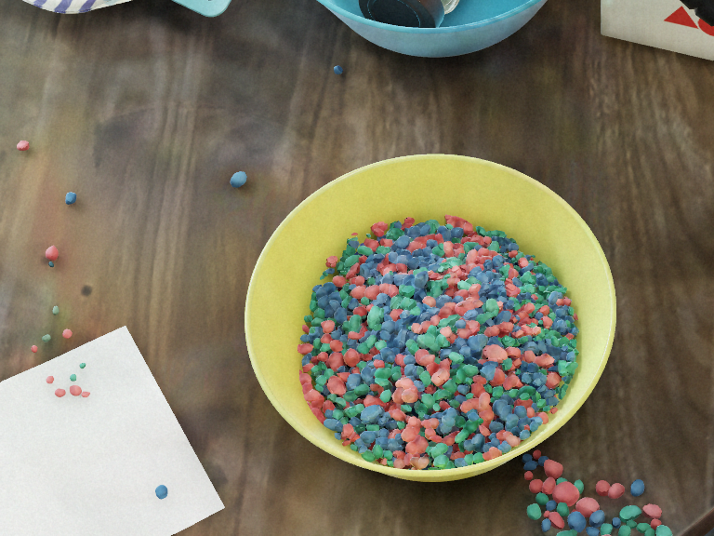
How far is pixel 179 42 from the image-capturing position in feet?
4.67

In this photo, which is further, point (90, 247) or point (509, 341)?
point (90, 247)

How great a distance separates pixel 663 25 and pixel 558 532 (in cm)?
28.9

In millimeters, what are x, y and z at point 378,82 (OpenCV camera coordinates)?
(12, -99, 1399)

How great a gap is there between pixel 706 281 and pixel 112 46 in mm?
350

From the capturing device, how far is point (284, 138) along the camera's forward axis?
4.543ft

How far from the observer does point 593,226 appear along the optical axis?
1342 millimetres

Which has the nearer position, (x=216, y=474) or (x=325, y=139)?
(x=216, y=474)

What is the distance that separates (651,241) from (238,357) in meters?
0.22

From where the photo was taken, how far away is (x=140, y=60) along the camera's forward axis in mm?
1418

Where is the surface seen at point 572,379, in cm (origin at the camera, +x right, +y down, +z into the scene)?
(10.4, 5.3, 126.2)

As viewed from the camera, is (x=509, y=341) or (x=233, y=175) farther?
(x=233, y=175)

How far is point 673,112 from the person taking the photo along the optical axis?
1.38 metres

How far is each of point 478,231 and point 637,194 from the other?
98 mm

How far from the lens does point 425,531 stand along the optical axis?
1.26 m

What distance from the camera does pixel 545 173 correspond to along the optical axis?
1361 mm

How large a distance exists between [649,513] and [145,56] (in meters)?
0.38

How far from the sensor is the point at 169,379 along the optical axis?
131.5 centimetres

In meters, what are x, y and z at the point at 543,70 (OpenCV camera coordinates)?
(0.099, -0.105, 1.395)

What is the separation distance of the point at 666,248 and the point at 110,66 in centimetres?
31.9

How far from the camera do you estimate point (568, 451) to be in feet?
4.19
